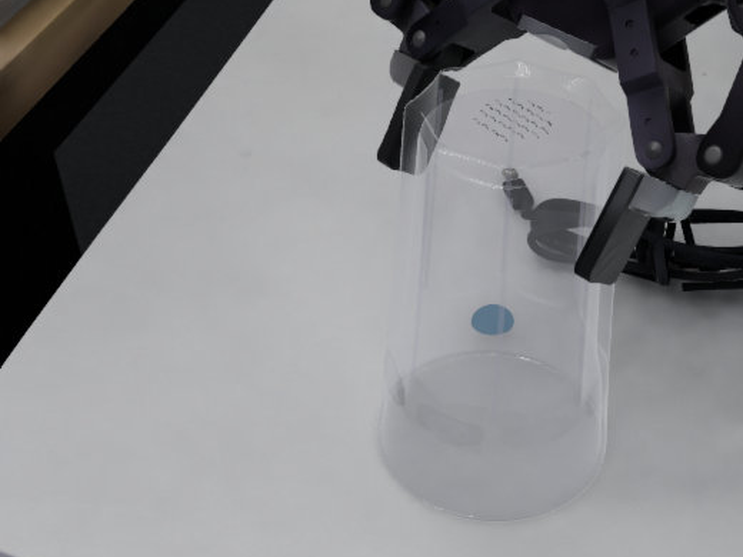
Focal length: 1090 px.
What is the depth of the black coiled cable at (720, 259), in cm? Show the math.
Actual span ≈ 3.8 cm
Endpoints: (720, 209), (720, 289)
Span in the image = 289 - 209 = 80 px
Distance = focal length × actual span / span in the image = 1090 × 3.8 / 80 = 51.8 cm
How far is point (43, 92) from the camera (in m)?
0.614
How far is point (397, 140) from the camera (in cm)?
37.9
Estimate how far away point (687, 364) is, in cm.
47.9
